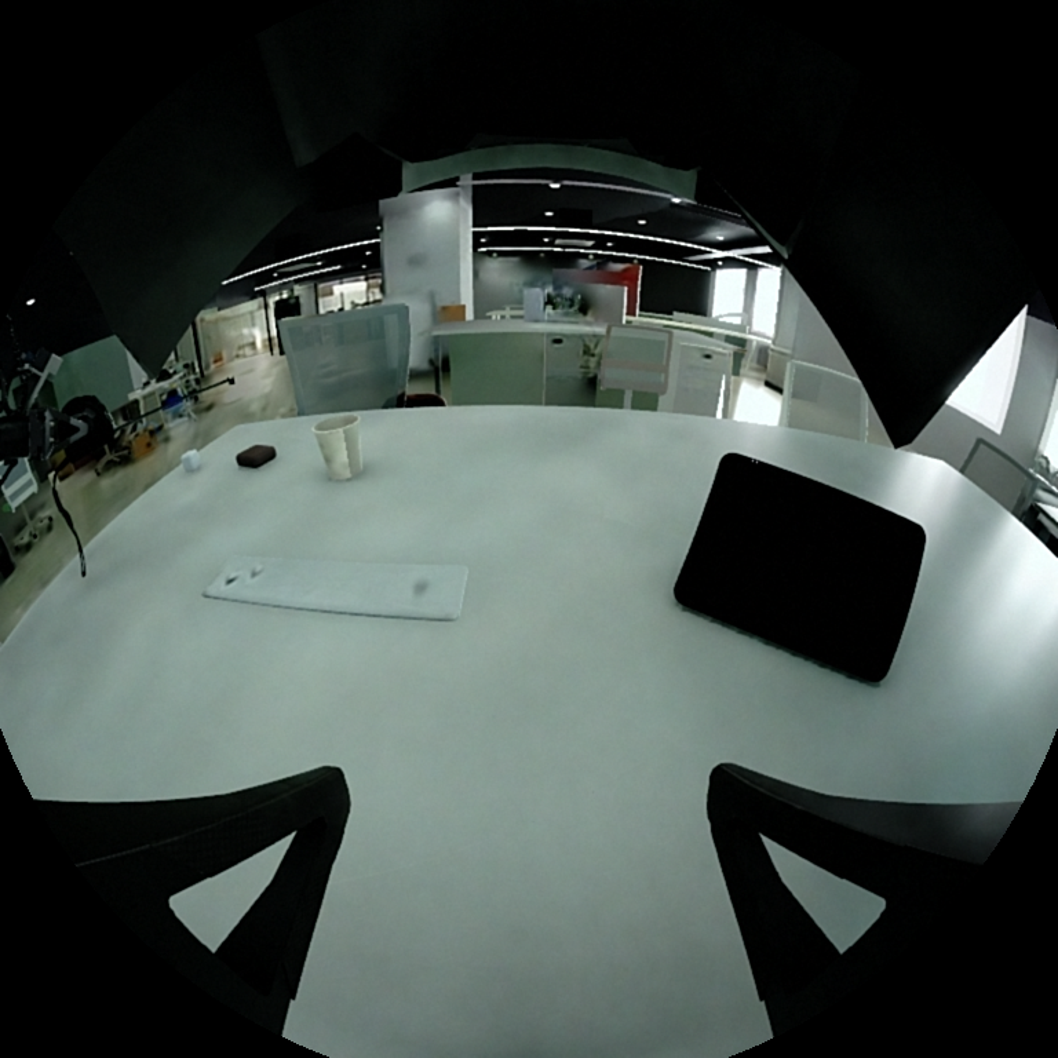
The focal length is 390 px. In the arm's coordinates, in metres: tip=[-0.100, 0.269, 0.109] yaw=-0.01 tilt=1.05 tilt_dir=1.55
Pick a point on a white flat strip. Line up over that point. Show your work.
White flat strip: at (258, 579)
Where the gripper would land: (525, 863)
Gap right in the picture ≈ -0.282 m
Gap up in the picture ≈ 0.223 m
Picture right, in the arm's axes = (cos(yaw), sin(yaw)) = (cos(-0.01), sin(-0.01)) = (1.000, -0.010)
Picture up, in the arm's axes = (-sin(yaw), cos(yaw)) = (0.010, 1.000)
Move = gap right × picture right + gap up × picture up = -0.282 × (1.000, -0.010) + 0.223 × (0.010, 1.000) = (-0.280, 0.226) m
Goal = tip + move = (-0.100, 0.269) + (-0.280, 0.226) = (-0.380, 0.495) m
Distance to move = √((-0.280)² + 0.226²) = 0.360 m
Lined up already (within 0.02 m)? 0.360 ≥ 0.02, so no
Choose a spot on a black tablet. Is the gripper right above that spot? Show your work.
Black tablet: at (867, 558)
Where the gripper would land: (525, 863)
Gap right in the picture ≈ 0.296 m
Gap up in the picture ≈ 0.165 m
Picture right, in the arm's axes = (cos(yaw), sin(yaw)) = (cos(-0.01), sin(-0.01)) = (1.000, -0.010)
Picture up, in the arm's axes = (-sin(yaw), cos(yaw)) = (0.010, 1.000)
Move = gap right × picture right + gap up × picture up = 0.296 × (1.000, -0.010) + 0.165 × (0.010, 1.000) = (0.298, 0.162) m
Goal = tip + move = (-0.100, 0.269) + (0.298, 0.162) = (0.198, 0.431) m
Distance to move = √(0.298² + 0.162²) = 0.339 m
Lined up (within 0.02 m)? 0.339 ≥ 0.02, so no
